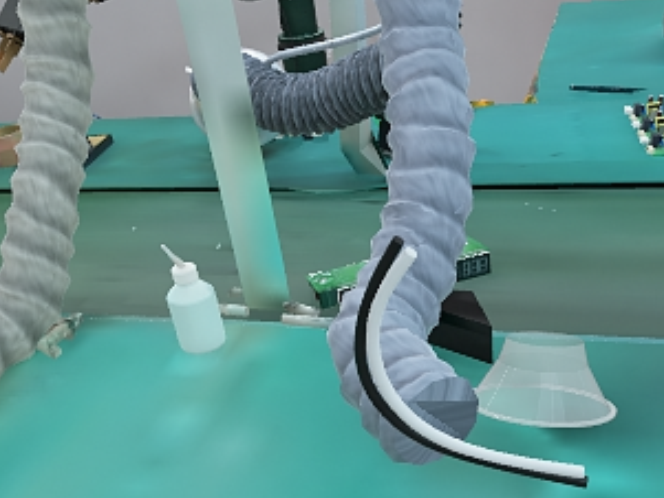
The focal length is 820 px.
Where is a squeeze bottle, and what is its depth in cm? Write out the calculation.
Position in the image: (195, 314)
Edges: (181, 260), (205, 352)
Apparent size = sqrt((205 - 181)^2 + (352 - 260)^2) = 95 px
Physical size ≈ 10.4 cm
Depth = focal length * physical size / apparent size = 820 * 10.4 / 95 = 89.8 cm
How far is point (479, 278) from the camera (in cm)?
96.3
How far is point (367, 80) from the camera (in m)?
0.987
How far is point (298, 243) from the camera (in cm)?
110.3
